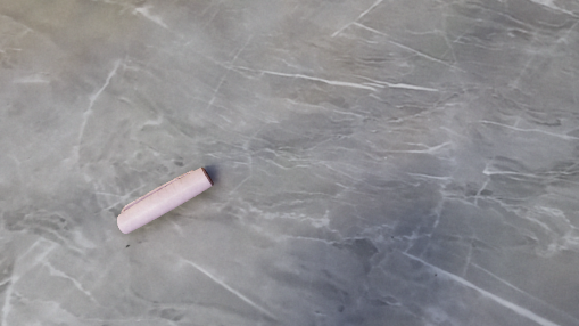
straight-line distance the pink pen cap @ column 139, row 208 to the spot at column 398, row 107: 17 centimetres.
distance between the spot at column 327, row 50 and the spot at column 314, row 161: 9 centimetres.
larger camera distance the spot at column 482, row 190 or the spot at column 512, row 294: The spot at column 482, row 190.
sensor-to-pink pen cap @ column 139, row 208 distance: 23 centimetres.
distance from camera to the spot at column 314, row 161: 25 centimetres.
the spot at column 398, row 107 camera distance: 25 centimetres.
